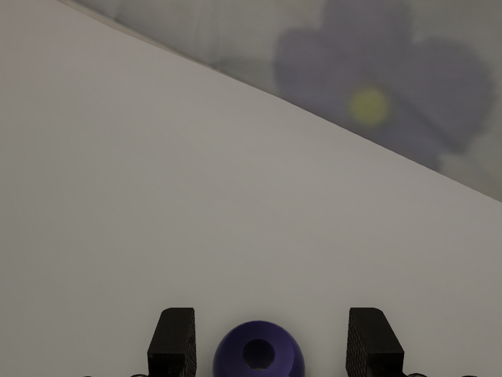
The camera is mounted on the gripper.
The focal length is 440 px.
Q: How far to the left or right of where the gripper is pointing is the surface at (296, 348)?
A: 0.8 centimetres to the right, approximately.
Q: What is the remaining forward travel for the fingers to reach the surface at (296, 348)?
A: Approx. 1.9 centimetres.
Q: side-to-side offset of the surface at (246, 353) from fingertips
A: For the surface at (246, 353): 0.7 centimetres to the left.
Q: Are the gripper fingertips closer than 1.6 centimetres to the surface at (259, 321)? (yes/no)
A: No.
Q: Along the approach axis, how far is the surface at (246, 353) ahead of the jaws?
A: That'd be 2.1 centimetres.
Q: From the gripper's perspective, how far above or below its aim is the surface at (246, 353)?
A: Estimate: 1.7 centimetres down.
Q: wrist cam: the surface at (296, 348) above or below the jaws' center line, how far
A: Target offset 1.4 centimetres down.
